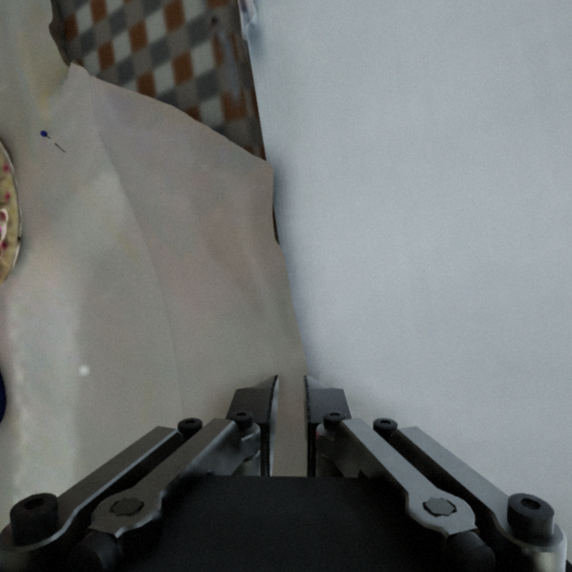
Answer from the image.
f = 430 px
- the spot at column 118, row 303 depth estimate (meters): 0.274
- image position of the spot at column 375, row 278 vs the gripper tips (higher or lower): higher
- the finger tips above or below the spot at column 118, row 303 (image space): below
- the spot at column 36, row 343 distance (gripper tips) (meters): 0.208
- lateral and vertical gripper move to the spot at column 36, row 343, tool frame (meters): left: 0.176, down: 0.014
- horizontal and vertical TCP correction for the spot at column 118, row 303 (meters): left: 0.111, up: 0.018
